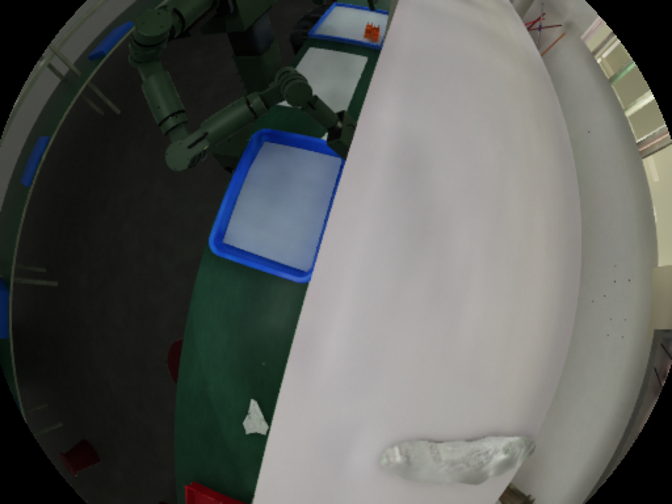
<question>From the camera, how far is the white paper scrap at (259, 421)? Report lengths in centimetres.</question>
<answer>62.0 centimetres</answer>
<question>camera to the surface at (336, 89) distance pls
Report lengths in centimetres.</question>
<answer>79.1 centimetres</answer>
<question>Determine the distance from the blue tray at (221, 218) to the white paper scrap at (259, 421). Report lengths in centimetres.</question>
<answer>65.2 centimetres</answer>
